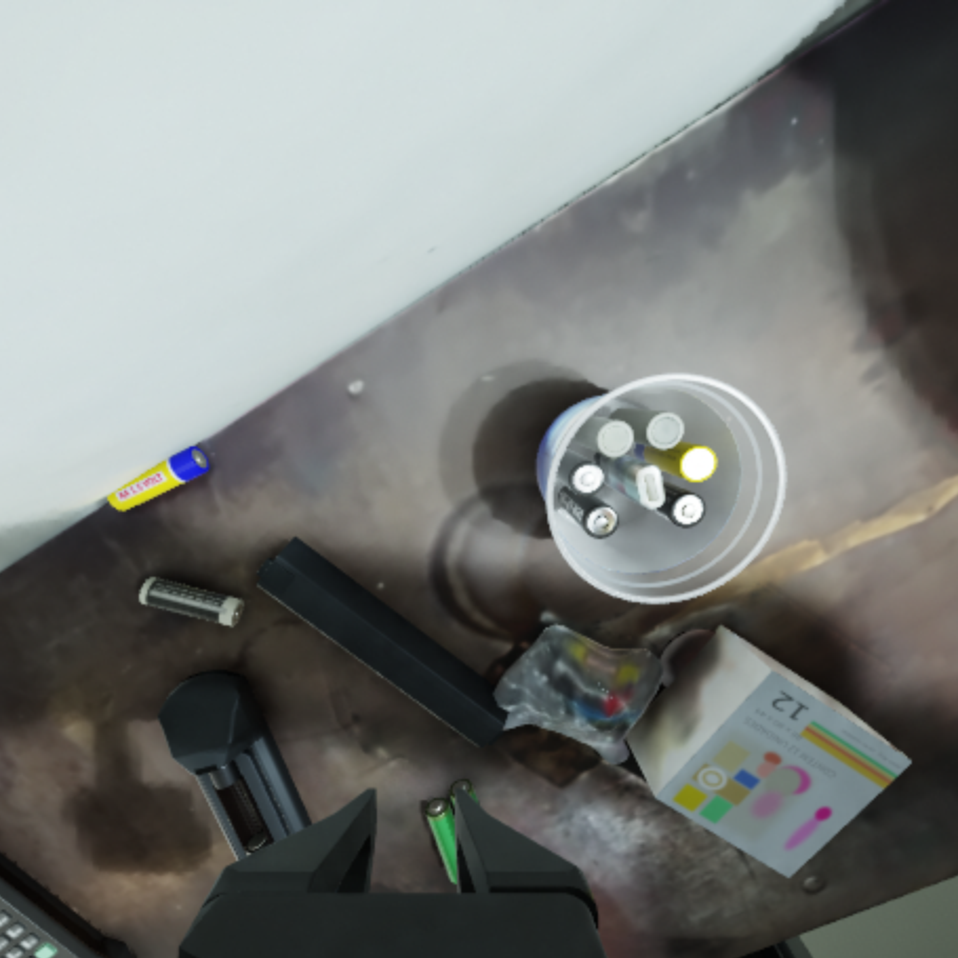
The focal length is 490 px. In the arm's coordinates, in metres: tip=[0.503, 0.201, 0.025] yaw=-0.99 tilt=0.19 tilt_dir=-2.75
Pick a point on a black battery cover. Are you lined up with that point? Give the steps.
Black battery cover: at (386, 632)
Going straight down, the gripper lands at: (429, 654)
Error right in the image ≈ -0.023 m
Error up in the image ≈ 0.015 m
Image right, in the arm's axes = (cos(yaw), sin(yaw)) = (cos(-0.99), sin(-0.99)) = (0.549, -0.836)
Image up, in the arm's axes = (-sin(yaw), cos(yaw)) = (0.836, 0.549)
Move = error right × image right + error up × image up = -0.023 × (0.549, -0.836) + 0.015 × (0.836, 0.549) = (0.000, 0.027) m
Target = tip + move = (0.503, 0.201) + (0.000, 0.027) = (0.503, 0.228) m
Distance to move = √(0.000² + 0.027²) = 0.027 m
Lined up (within 0.02 m)? 0.027 ≥ 0.02, so no
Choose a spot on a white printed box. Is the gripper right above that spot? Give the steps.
White printed box: at (704, 725)
Going straight down, the gripper lands at: (429, 654)
Error right in the image ≈ 0.130 m
Error up in the image ≈ -0.017 m
Image right, in the arm's axes = (cos(yaw), sin(yaw)) = (cos(-0.99), sin(-0.99)) = (0.549, -0.836)
Image up, in the arm's axes = (-sin(yaw), cos(yaw)) = (0.836, 0.549)
Move = error right × image right + error up × image up = 0.130 × (0.549, -0.836) + (-0.017) × (0.836, 0.549) = (0.057, -0.118) m
Target = tip + move = (0.503, 0.201) + (0.057, -0.118) = (0.560, 0.083) m
Distance to move = √(0.057² + (-0.118)²) = 0.131 m
Lined up (within 0.02 m)? 0.131 ≥ 0.02, so no
